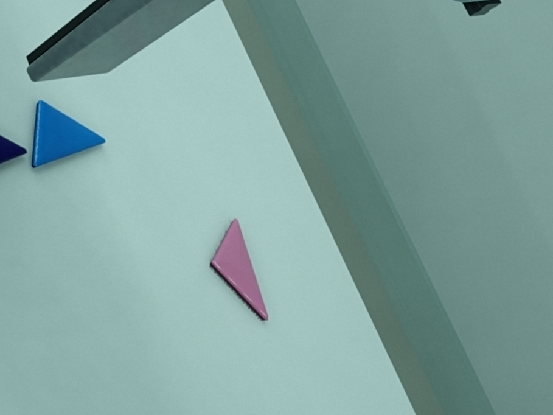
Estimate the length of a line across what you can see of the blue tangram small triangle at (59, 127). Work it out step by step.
True span: about 1.8 cm
Edges: (51, 105), (69, 155)
Apparent span = sqrt((69 - 51)^2 + (155 - 105)^2) = 53 px
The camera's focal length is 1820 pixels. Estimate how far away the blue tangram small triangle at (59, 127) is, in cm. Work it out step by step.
Depth = focal length * true span / apparent span = 1820 * 1.8 / 53 = 61.8 cm
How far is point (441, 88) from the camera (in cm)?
210.8
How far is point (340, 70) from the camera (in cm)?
218.8
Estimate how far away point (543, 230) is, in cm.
204.2
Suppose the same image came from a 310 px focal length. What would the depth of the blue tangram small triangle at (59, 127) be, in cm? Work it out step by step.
Depth = focal length * true span / apparent span = 310 * 1.8 / 53 = 10.5 cm
